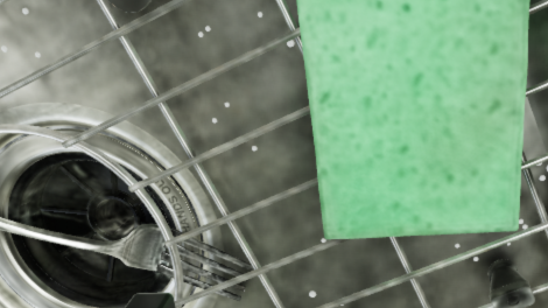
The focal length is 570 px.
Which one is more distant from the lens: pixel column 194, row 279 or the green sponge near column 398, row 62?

pixel column 194, row 279

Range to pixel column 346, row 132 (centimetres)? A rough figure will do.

20 cm

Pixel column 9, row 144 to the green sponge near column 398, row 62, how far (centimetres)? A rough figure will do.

20 cm

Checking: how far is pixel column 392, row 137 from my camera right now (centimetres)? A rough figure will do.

20 cm

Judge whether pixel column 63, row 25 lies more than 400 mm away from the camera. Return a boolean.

false

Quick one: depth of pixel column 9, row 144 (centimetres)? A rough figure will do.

30 cm

